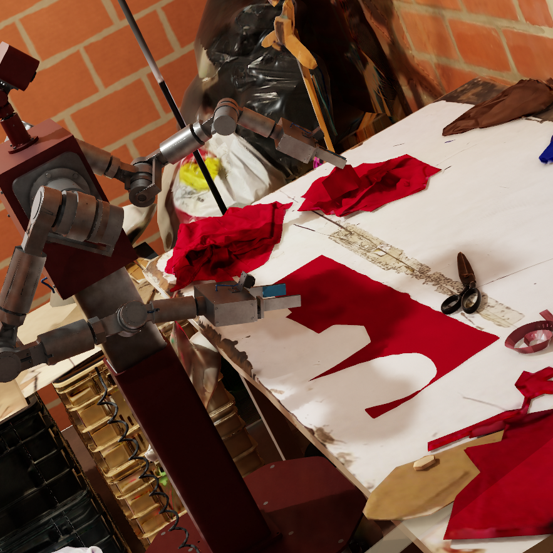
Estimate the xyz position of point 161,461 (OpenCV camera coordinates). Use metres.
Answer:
(-0.253, 0.405, 3.038)

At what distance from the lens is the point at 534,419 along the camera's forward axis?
7.027ft

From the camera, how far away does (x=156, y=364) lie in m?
2.947

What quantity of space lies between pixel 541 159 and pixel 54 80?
2.153 m

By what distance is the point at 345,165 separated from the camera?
3.325m

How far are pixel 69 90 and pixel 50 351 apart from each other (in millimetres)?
2338

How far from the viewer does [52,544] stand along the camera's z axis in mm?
3721

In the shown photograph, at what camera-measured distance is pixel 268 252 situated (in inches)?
129.44

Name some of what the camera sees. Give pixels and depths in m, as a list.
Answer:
- pink measuring tape (552, 325): 2.379 m
- large red fabric sheet (330, 302): 2.885 m

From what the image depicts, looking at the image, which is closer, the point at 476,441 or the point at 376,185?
the point at 476,441

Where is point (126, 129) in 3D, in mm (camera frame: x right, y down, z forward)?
(-522, -509, 4804)

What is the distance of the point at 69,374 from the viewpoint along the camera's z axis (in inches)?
148.53

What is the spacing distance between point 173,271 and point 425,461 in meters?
1.298

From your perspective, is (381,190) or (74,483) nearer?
(381,190)

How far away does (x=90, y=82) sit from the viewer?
4724mm

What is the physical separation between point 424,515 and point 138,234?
2.253 metres

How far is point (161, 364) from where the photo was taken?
2.951 meters
